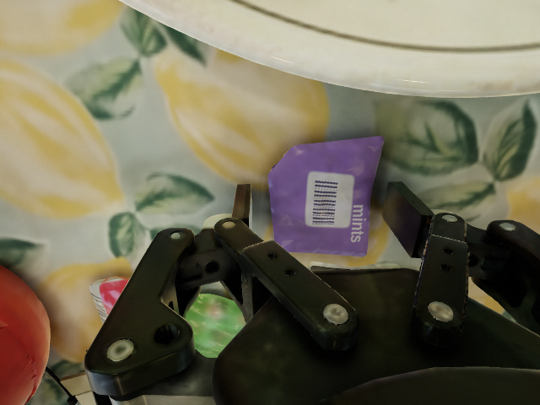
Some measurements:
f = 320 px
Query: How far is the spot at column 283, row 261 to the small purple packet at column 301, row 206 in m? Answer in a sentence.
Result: distance from the spot at column 283, row 261 to the small purple packet at column 301, row 206 is roughly 0.070 m
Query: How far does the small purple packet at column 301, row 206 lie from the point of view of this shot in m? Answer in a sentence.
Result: The small purple packet at column 301, row 206 appears at a camera distance of 0.162 m.
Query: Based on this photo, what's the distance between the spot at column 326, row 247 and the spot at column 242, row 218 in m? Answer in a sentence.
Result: Measured in 3D, the distance from the spot at column 326, row 247 to the spot at column 242, row 218 is 0.065 m.
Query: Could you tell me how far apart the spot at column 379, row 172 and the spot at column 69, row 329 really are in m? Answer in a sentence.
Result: The spot at column 379, row 172 and the spot at column 69, row 329 are 0.208 m apart.
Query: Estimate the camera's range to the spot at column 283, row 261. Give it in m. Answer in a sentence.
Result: Looking through the camera, the spot at column 283, row 261 is about 0.094 m away.
